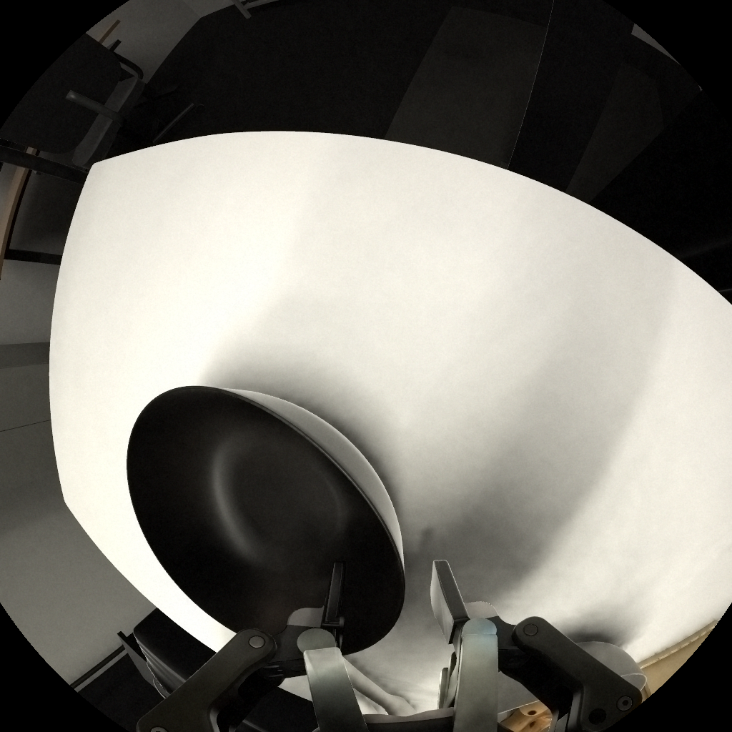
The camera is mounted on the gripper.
The image puts point (350, 107) at a depth of 86 cm.
The direct distance between point (540, 500) and point (287, 365) works out to 17 cm.
Comparing how far point (502, 606) and point (377, 124) are from the camera, the nearer is point (502, 606).
Measured from the camera, point (434, 548) is 16 cm away.
A string stretched from point (377, 124) to point (587, 580) would measure 126 cm.
The camera is separated from point (540, 500) by 14 cm.
Measured in 3D, the distance from point (434, 548) to point (350, 107) is 132 cm.
Point (287, 365) is at a depth of 17 cm.
